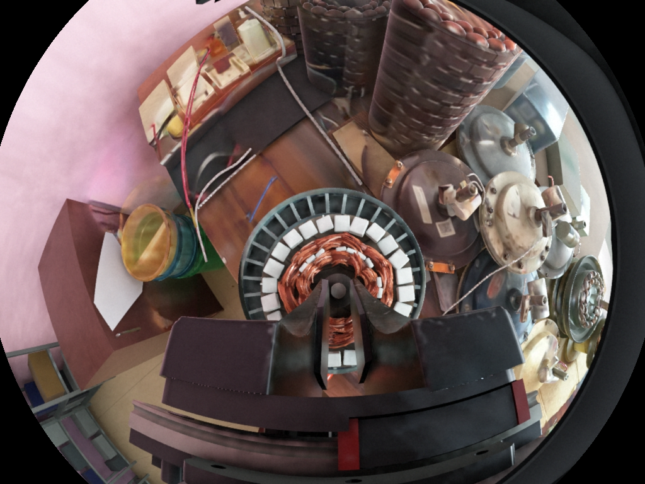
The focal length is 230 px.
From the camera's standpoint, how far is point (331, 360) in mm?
146

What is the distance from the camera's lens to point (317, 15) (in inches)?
8.19

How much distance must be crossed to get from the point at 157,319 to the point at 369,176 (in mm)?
830

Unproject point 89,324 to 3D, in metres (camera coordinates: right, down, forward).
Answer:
(-0.703, 0.248, 0.413)

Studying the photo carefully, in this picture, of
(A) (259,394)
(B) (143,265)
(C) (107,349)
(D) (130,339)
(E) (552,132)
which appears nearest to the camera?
(A) (259,394)

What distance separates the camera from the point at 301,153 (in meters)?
0.383

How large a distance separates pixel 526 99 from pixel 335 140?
1.305 ft

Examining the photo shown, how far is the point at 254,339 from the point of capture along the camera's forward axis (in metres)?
0.032

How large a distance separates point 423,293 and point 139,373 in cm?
196.1

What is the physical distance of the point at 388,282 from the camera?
15.2 centimetres

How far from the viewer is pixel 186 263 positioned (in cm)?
78.4

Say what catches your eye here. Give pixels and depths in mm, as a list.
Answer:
- white fan motor (511,219): 241 mm

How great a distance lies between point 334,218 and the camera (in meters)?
0.172

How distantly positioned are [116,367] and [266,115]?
0.974 meters

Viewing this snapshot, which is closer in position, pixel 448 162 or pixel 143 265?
pixel 448 162

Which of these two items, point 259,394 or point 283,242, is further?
point 283,242

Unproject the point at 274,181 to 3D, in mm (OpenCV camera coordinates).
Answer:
(-81, -103, 381)

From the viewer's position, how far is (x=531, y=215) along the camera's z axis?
0.224 m
